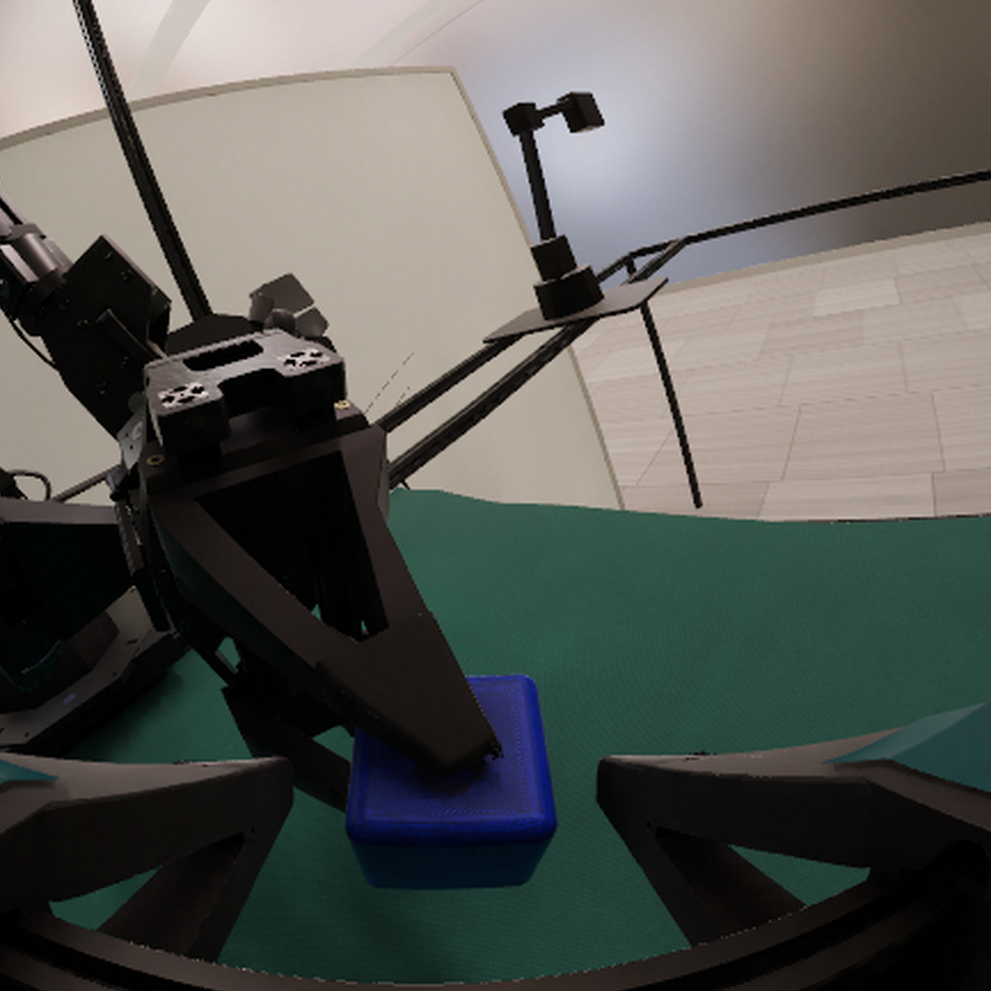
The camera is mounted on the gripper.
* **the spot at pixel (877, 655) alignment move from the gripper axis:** Right: 17.2 centimetres, down: 1.2 centimetres
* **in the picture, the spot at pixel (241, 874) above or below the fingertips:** Below
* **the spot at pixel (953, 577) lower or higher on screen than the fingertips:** Higher
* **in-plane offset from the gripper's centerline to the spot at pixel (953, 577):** Right: 22.2 centimetres, up: 1.2 centimetres
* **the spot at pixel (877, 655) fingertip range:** 18.1 centimetres
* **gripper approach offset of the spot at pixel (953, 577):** 5.7 centimetres
